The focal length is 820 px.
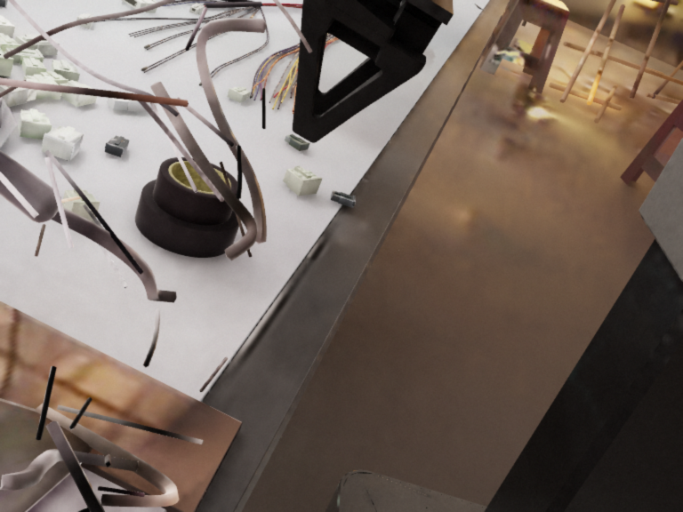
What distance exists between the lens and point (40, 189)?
272 mm

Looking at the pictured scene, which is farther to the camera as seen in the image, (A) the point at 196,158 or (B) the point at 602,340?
(B) the point at 602,340

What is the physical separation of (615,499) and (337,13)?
0.574 meters

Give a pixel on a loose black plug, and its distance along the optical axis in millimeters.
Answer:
(117, 141), 555 millimeters

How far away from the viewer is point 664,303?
0.712 m

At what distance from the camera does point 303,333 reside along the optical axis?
46.0cm

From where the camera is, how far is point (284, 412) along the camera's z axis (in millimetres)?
398

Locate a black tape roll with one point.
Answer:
(153,217)

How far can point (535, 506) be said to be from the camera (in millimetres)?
821

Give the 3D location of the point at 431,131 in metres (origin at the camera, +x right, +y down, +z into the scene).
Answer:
(0.094, -0.130, 0.851)

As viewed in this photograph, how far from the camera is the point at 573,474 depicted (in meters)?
0.772

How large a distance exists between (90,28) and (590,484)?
2.044ft

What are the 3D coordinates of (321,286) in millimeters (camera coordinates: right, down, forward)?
(-12, 19, 510)

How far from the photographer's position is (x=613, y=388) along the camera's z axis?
2.460 ft

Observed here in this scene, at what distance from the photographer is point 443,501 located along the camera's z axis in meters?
1.181

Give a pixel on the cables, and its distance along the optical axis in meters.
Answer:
[207, 174], 0.357 meters

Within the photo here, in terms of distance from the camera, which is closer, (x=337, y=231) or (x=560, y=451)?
(x=337, y=231)

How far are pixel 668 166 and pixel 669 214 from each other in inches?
2.20

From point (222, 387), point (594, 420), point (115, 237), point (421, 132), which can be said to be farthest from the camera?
point (421, 132)

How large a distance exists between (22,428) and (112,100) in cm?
34.8

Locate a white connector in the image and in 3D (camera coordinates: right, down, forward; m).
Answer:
(40, 123), at (-0.194, -0.086, 0.529)
